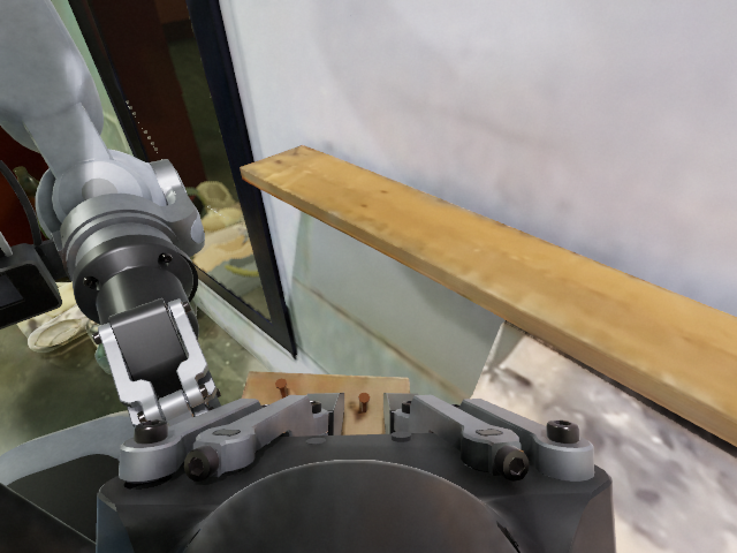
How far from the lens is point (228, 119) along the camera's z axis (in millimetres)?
553

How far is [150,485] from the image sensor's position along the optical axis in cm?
7.9

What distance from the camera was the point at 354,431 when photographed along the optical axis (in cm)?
19.4

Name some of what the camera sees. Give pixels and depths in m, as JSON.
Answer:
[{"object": "long orange plank", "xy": [551, 300], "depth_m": 0.258}]

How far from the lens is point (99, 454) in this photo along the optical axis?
0.57 metres

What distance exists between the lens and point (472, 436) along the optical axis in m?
0.08

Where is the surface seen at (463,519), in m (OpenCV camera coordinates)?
(0.010, 0.025, 0.043)

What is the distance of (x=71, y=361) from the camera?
1085mm

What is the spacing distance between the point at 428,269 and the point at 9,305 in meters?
0.27

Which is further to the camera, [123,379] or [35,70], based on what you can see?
[35,70]

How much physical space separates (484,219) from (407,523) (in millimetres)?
319

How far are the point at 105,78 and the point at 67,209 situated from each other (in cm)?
65.9

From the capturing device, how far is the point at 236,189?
644 millimetres

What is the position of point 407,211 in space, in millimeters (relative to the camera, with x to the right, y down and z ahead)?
(32, -55, 348)

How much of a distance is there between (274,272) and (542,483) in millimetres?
664

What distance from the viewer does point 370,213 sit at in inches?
13.64

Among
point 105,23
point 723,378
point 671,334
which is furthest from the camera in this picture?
point 105,23

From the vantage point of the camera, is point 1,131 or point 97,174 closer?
point 97,174
